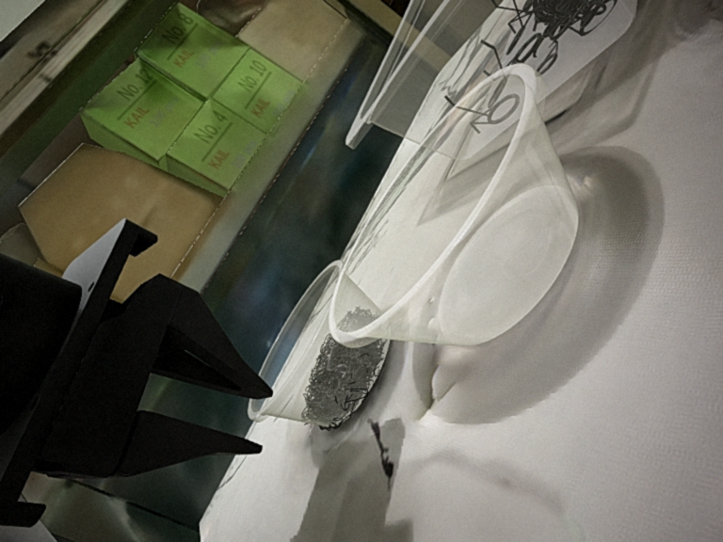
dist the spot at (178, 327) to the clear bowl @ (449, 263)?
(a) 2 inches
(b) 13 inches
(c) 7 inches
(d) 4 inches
(d) 4 inches
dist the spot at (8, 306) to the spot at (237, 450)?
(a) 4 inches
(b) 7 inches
(a) 4 inches
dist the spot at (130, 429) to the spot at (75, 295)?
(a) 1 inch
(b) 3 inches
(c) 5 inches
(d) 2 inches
(d) 2 inches
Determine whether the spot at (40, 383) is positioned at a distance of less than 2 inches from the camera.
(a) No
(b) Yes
(a) No
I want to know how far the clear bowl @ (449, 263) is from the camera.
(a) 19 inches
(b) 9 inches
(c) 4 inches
(c) 4 inches
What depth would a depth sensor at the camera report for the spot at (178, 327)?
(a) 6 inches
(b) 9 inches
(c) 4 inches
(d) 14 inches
(a) 6 inches
